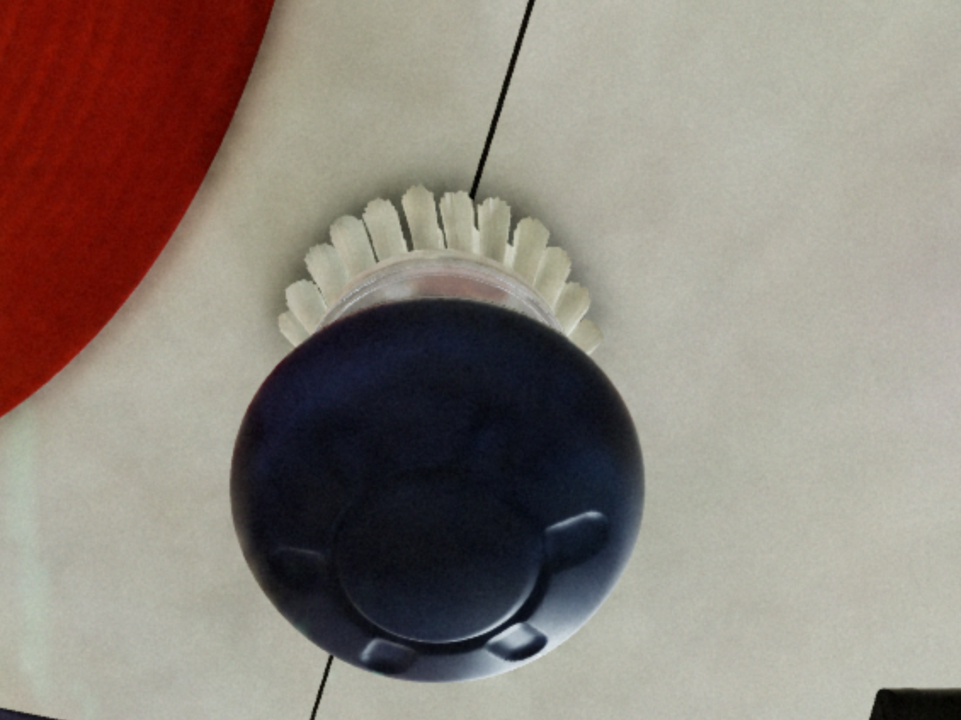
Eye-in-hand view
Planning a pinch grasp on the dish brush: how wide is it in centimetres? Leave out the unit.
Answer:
5.2
